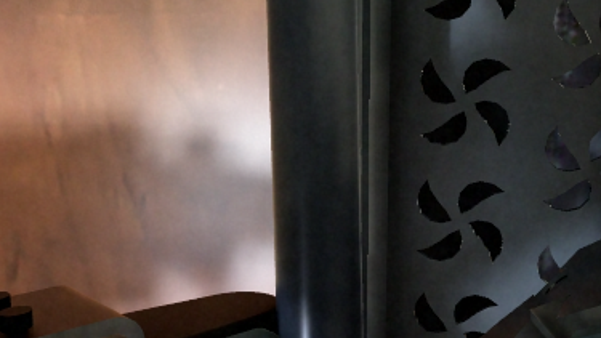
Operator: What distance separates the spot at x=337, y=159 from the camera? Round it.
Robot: 10 centimetres
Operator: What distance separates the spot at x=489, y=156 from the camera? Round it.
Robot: 22 centimetres
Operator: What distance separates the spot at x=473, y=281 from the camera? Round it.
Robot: 23 centimetres
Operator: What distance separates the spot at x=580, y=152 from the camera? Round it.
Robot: 21 centimetres
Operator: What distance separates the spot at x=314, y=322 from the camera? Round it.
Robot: 10 centimetres
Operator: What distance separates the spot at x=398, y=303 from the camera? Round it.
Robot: 24 centimetres
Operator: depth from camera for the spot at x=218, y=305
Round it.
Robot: 12 centimetres
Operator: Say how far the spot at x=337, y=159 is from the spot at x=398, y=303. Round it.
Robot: 14 centimetres
